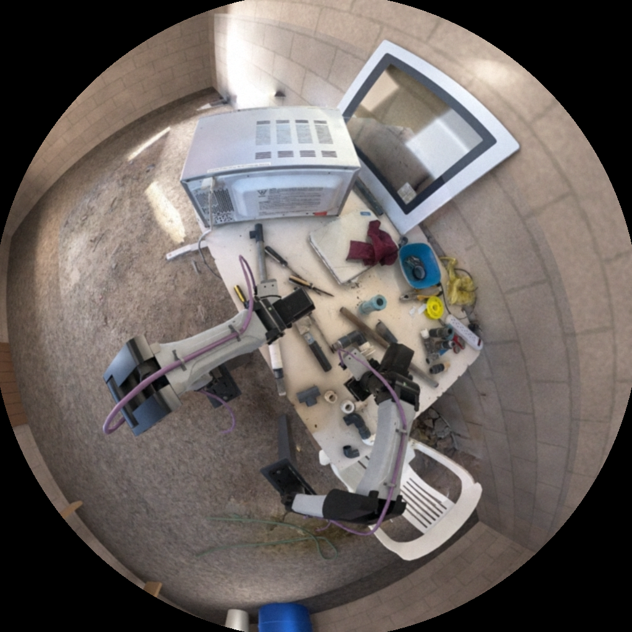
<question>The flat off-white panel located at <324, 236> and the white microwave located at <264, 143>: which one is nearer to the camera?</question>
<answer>The white microwave</answer>
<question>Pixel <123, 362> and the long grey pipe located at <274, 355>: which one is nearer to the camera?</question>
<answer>Pixel <123, 362></answer>
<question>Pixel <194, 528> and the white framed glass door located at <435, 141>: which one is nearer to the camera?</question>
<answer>The white framed glass door located at <435, 141></answer>
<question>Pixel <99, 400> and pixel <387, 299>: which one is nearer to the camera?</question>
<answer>Pixel <387, 299></answer>
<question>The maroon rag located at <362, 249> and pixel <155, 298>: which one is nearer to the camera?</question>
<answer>The maroon rag located at <362, 249></answer>
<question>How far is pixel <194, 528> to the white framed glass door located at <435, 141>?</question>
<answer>104in</answer>
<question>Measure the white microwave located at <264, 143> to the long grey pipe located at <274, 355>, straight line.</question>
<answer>23in</answer>
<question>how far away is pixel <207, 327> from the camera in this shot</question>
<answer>52in</answer>
